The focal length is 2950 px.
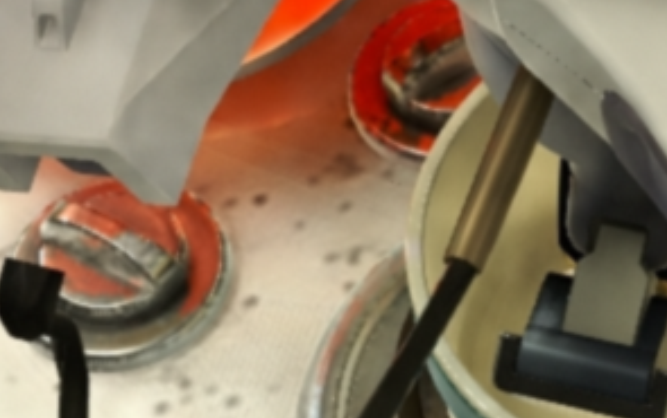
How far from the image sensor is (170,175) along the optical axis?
18.40 inches

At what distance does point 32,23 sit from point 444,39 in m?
0.238

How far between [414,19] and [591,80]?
291 mm

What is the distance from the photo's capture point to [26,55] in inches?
18.56

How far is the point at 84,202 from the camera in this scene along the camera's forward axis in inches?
27.49

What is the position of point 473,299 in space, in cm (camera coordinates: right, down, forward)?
(3.1, 2.0, 64.4)

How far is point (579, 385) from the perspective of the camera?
1.700ft

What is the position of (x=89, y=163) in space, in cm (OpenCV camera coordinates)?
(-3.9, -0.7, 47.9)

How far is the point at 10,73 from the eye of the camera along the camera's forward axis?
1.546 feet

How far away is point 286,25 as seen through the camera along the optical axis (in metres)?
0.682

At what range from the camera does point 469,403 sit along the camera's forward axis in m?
0.572

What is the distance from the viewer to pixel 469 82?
703 millimetres

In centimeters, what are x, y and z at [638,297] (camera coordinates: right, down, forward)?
(5.4, 1.6, 51.9)

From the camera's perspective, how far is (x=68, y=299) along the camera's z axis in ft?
2.237
